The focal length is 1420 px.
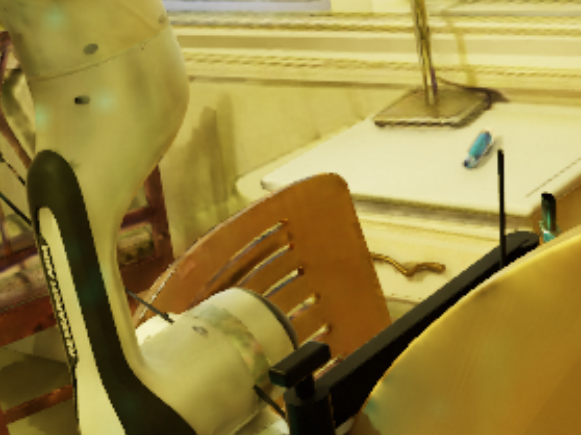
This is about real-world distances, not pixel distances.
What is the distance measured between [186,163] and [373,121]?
24.04 inches

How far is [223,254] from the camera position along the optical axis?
1.64 m

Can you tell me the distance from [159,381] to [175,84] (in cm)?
21.2

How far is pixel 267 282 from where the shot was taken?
1685mm

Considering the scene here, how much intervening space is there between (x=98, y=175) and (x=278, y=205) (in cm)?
73.6

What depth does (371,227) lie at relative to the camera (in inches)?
81.00

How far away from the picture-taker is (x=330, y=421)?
77.9 cm

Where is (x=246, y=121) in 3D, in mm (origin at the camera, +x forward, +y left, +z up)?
(2667, 82, 179)

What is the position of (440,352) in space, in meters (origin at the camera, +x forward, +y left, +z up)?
(0.715, -0.076, -0.068)

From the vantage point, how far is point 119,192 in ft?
3.24

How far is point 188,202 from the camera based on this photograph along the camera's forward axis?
112.81 inches

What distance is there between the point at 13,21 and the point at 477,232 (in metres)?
1.07

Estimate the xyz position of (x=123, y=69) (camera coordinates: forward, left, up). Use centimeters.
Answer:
(97.3, 11.3, 10.0)

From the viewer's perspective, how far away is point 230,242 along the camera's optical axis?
1.65 meters

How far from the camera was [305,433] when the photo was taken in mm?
775

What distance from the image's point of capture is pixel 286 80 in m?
2.56
